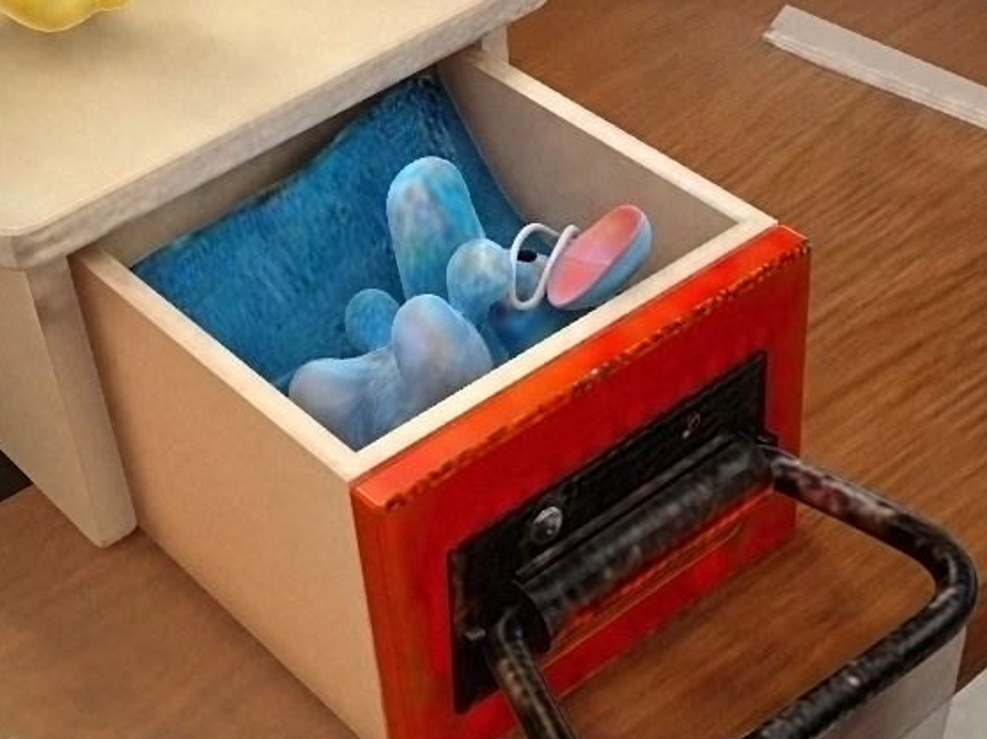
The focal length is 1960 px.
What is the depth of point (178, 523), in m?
0.444
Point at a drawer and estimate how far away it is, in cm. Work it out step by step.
Location: (628, 486)
Edges: (234, 616), (807, 316)
Apparent size = sqrt((807 - 234)^2 + (616 - 316)^2) = 647 px
Actual size: about 14.0 cm
Distance = focal length * actual size / apparent size = 1960 * 14.0 / 647 = 42.4 cm
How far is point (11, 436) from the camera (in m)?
0.477
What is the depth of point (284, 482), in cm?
37.8
